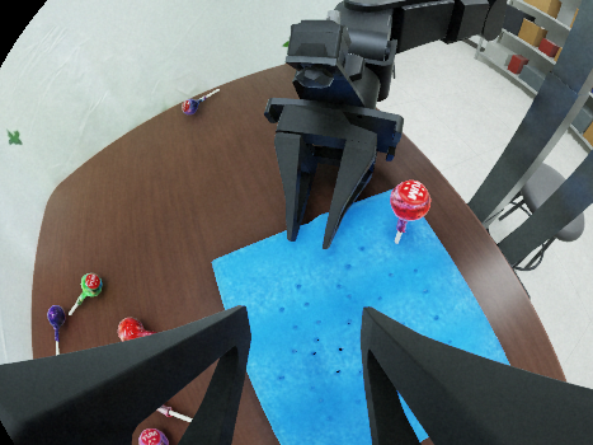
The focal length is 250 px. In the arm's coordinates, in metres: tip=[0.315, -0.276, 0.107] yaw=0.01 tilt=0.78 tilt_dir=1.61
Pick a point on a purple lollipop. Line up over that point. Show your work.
Purple lollipop: pixel (59, 315)
Going straight down, the gripper lands at: (318, 341)
Error right in the picture ≈ -0.303 m
Error up in the picture ≈ -0.015 m (measured in the arm's xy plane; from this camera angle, the point appears above the landing spot)
Picture right, in the arm's axes = (cos(yaw), sin(yaw)) = (cos(0.01), sin(0.01)) = (1.000, 0.010)
Picture up, in the arm's axes = (-sin(yaw), cos(yaw)) = (-0.010, 1.000)
Move = error right × picture right + error up × picture up = -0.303 × (1.000, 0.010) + (-0.015) × (-0.010, 1.000) = (-0.303, -0.018) m
New position = tip + move = (0.315, -0.276) + (-0.303, -0.018) = (0.012, -0.294) m
Distance to move = √((-0.303)² + (-0.018)²) = 0.304 m
Lined up before moving (within 0.02 m)? 0.304 ≥ 0.02, so no
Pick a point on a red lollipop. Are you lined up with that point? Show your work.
Red lollipop: pixel (417, 205)
Going straight down, the gripper lands at: (318, 341)
Error right in the picture ≈ 0.061 m
Error up in the picture ≈ 0.070 m
Picture right, in the arm's axes = (cos(yaw), sin(yaw)) = (cos(0.01), sin(0.01)) = (1.000, 0.010)
Picture up, in the arm's axes = (-sin(yaw), cos(yaw)) = (-0.010, 1.000)
Move = error right × picture right + error up × picture up = 0.061 × (1.000, 0.010) + 0.070 × (-0.010, 1.000) = (0.060, 0.071) m
New position = tip + move = (0.315, -0.276) + (0.060, 0.071) = (0.375, -0.205) m
Distance to move = √(0.060² + 0.071²) = 0.093 m
Lined up (within 0.02 m)? 0.093 ≥ 0.02, so no
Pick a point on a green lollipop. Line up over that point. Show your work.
Green lollipop: pixel (88, 280)
Going straight down, the gripper lands at: (318, 341)
Error right in the picture ≈ -0.242 m
Error up in the picture ≈ 0.031 m
Picture right, in the arm's axes = (cos(yaw), sin(yaw)) = (cos(0.01), sin(0.01)) = (1.000, 0.010)
Picture up, in the arm's axes = (-sin(yaw), cos(yaw)) = (-0.010, 1.000)
Move = error right × picture right + error up × picture up = -0.242 × (1.000, 0.010) + 0.031 × (-0.010, 1.000) = (-0.242, 0.029) m
New position = tip + move = (0.315, -0.276) + (-0.242, 0.029) = (0.073, -0.247) m
Distance to move = √((-0.242)² + 0.029²) = 0.244 m
Lined up before moving (within 0.02 m)? 0.244 ≥ 0.02, so no
